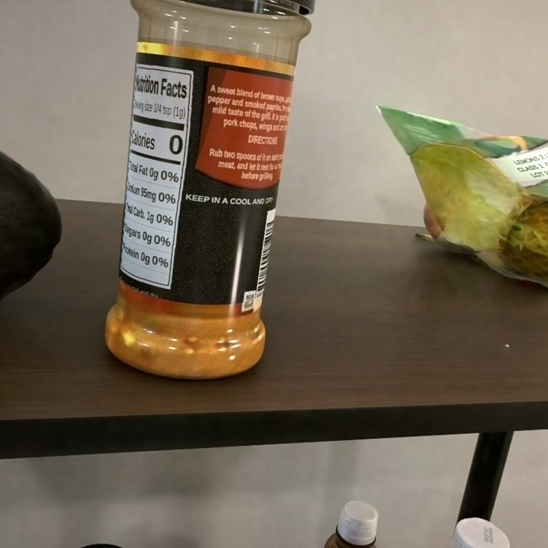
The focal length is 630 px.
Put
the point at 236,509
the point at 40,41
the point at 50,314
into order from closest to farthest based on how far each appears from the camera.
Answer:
the point at 50,314
the point at 40,41
the point at 236,509

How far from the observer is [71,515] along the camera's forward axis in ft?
2.08

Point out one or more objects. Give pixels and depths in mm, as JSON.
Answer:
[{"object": "spice bottle", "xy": [232, 108], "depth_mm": 179}]

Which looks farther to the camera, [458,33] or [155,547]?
[155,547]

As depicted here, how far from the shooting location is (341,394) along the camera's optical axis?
20.8 centimetres

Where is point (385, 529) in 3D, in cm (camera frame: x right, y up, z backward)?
(13.5, -31.0, -76.9)

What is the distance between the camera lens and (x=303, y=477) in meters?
0.71

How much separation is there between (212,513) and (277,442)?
1.761ft

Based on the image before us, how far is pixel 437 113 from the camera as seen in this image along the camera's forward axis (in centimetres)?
63.5

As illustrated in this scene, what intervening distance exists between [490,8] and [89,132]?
0.40 metres

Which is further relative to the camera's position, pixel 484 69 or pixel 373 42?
pixel 484 69

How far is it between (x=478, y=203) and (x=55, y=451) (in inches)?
12.52

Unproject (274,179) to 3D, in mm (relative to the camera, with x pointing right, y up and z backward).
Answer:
(0, 30, -199)

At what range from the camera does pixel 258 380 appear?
0.21 meters

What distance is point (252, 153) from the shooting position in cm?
18.7

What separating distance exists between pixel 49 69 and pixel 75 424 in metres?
0.42

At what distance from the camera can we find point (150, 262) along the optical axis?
0.634ft

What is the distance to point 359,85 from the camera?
0.60 meters
